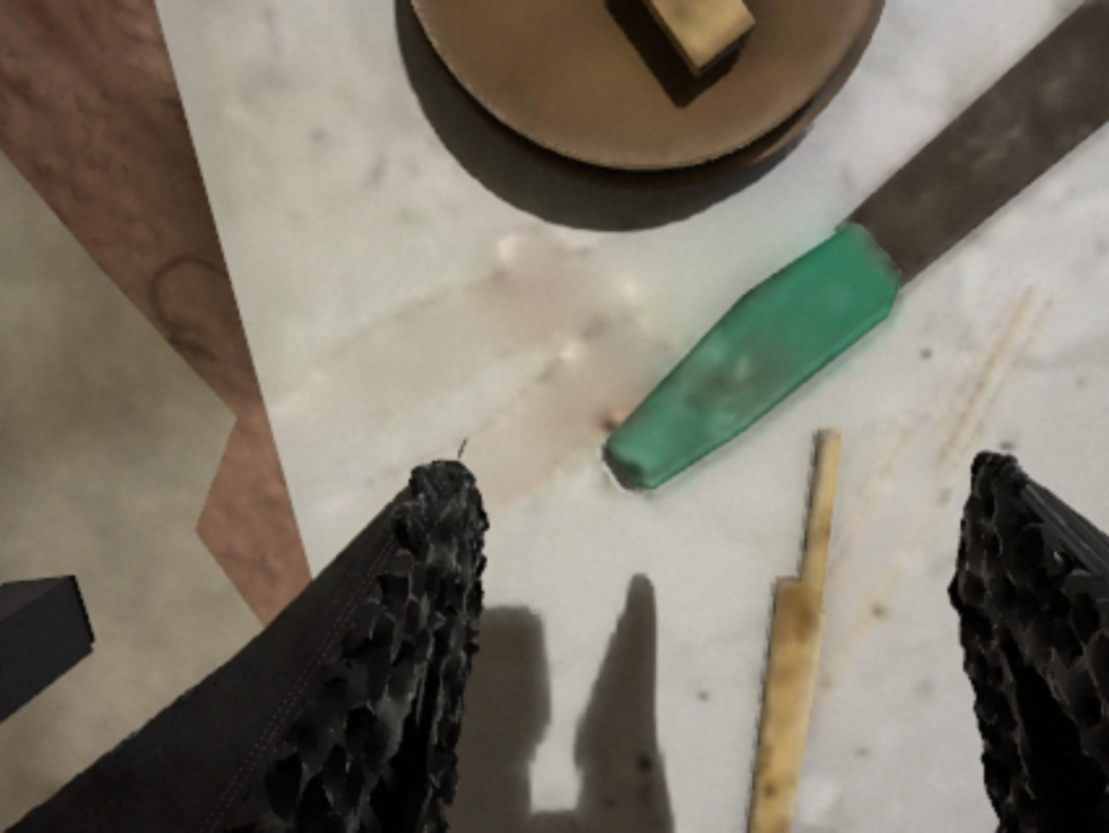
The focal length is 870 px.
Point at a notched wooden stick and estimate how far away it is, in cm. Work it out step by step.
Pixel: (795, 685)
Opposite edges: (770, 627), (822, 633)
Apparent span = √((822 - 770)² + (633 - 627)²) = 52 px
Actual span ≈ 1.5 cm
Distance from the camera = focal length · actual span / apparent span = 870 · 1.5 / 52 = 25.1 cm
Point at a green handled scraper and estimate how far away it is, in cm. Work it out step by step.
Pixel: (738, 357)
Opposite edges: (863, 203), (921, 270)
Apparent span = √((921 - 863)² + (270 - 203)²) = 89 px
Actual span ≈ 2.3 cm
Distance from the camera = focal length · actual span / apparent span = 870 · 2.3 / 89 = 22.5 cm
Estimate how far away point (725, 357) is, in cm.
22.8
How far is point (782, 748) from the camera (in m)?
0.26
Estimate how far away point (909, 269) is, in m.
0.23
